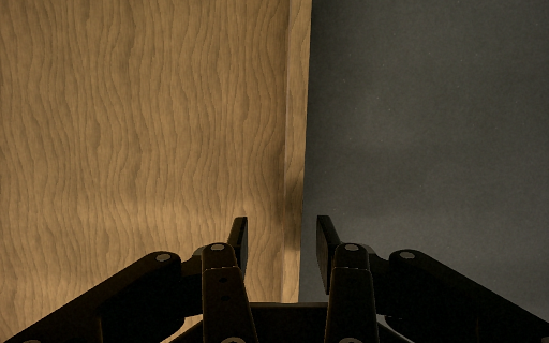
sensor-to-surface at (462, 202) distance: 20 cm
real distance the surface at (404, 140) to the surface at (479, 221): 7 cm
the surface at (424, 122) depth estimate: 19 cm
